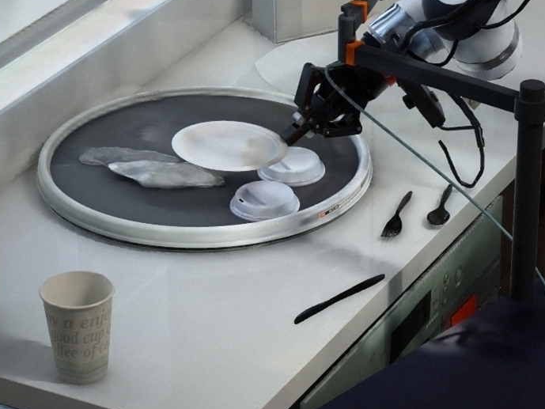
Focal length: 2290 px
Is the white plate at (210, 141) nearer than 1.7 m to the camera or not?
No.

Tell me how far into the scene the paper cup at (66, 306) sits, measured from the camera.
2.6 m.

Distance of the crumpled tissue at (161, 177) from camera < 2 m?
No.

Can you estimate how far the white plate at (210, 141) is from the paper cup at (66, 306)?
0.5 m.

